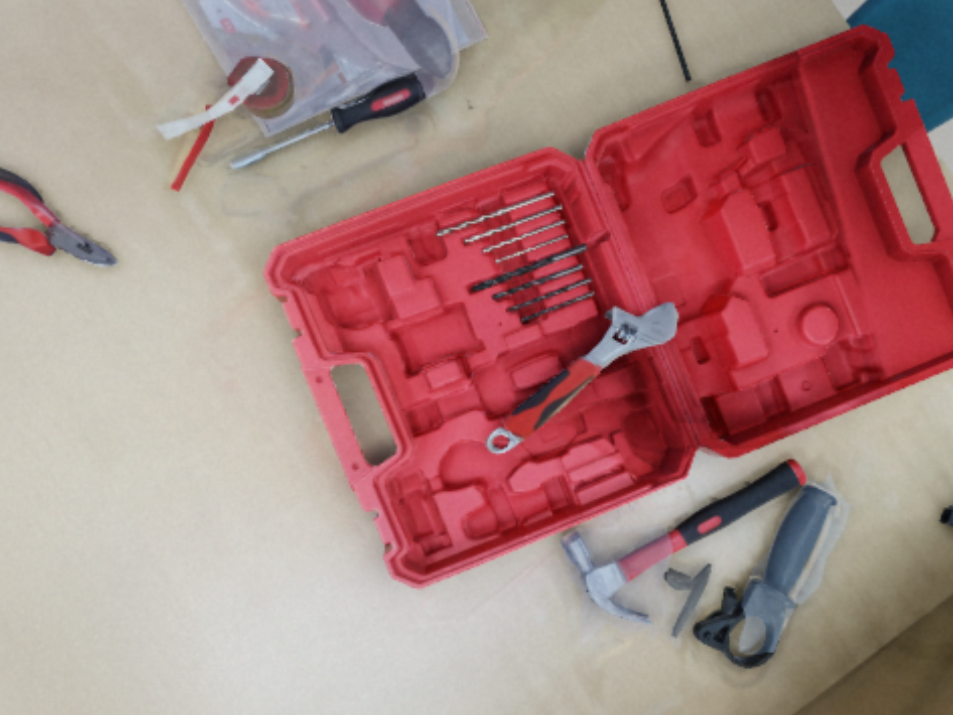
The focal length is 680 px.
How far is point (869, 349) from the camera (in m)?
0.595
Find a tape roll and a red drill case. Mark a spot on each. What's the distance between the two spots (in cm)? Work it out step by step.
Tape roll: at (252, 69), depth: about 57.4 cm
Red drill case: at (796, 164), depth: about 59.2 cm
Offset in the image plane: about 47.2 cm
Depth offset = 59.2 - 57.4 = 1.8 cm
Straight-line distance = sqrt(offset in the image plane^2 + depth offset^2) = sqrt(47.2^2 + 1.8^2) = 47.2 cm
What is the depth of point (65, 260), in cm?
60.2
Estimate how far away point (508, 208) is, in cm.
59.4
